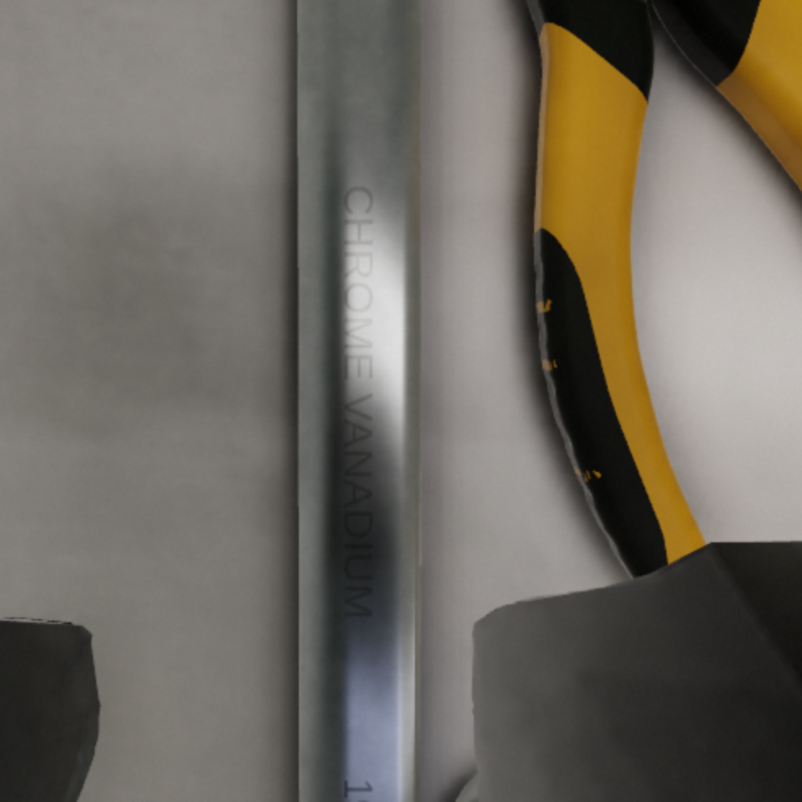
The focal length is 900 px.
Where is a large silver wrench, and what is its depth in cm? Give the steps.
Location: (376, 588)
Edge pixels: (298, 378), (421, 378)
Apparent span = 421 − 298 = 123 px
Physical span ≈ 1.7 cm
Depth = focal length × physical span ÷ apparent span = 900 × 1.7 ÷ 123 = 12.4 cm
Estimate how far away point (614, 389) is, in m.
0.121
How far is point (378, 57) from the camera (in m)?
0.124
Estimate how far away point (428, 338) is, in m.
0.135
